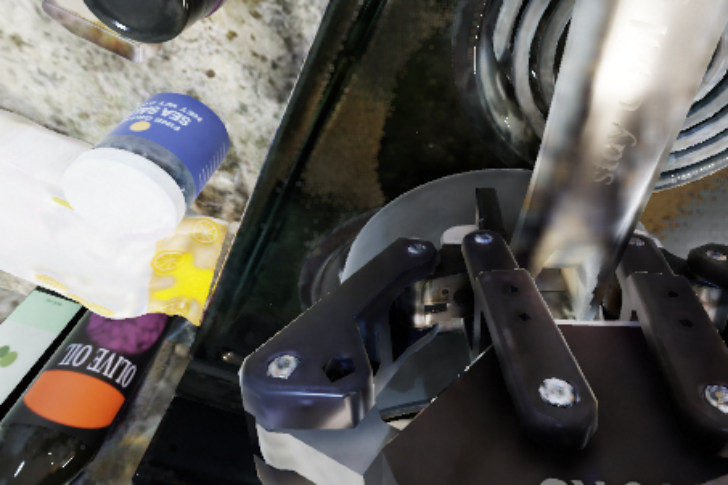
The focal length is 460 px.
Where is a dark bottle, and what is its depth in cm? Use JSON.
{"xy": [82, 408], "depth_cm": 35.2}
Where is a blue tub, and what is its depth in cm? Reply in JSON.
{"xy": [196, 154], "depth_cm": 29.7}
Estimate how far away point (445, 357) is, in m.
0.141
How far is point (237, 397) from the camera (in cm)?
42.8
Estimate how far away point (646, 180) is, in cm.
9.1
